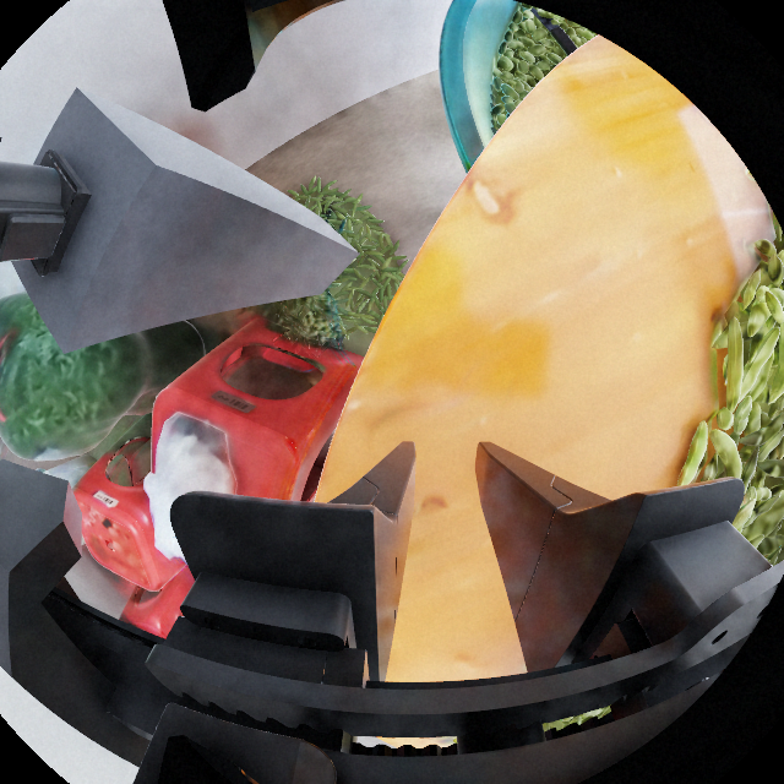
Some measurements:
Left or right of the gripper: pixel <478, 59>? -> From what I can see, right.
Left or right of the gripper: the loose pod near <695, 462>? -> From what I can see, right.
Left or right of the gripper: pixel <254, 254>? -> From what I can see, left.
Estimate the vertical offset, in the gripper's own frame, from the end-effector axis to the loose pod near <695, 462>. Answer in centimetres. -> Move 2.9 centimetres down.
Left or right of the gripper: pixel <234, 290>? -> From what I can see, left.
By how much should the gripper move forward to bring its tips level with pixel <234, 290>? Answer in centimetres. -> 27.9 centimetres ahead.
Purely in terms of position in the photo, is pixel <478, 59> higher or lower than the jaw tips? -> In the photo, pixel <478, 59> appears higher than the jaw tips.
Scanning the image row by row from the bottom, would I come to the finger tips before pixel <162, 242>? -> Yes.
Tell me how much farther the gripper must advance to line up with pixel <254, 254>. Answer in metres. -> Estimated 0.256 metres.
